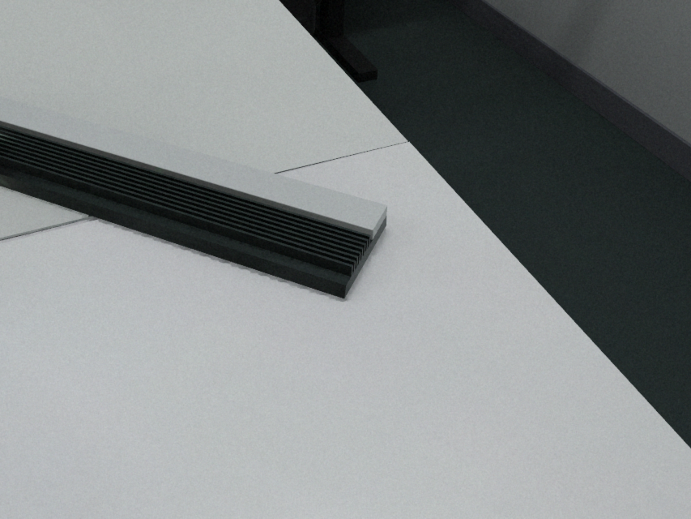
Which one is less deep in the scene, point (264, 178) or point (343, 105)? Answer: Between point (264, 178) and point (343, 105), the lens is nearest to point (264, 178).
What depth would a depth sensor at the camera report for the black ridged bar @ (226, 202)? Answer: The z-distance from the camera to the black ridged bar @ (226, 202) is 0.550 meters.
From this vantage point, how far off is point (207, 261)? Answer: Point (207, 261) lies at roughly 0.534 meters from the camera.
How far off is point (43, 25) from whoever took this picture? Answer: The camera depth at point (43, 25) is 0.819 meters.
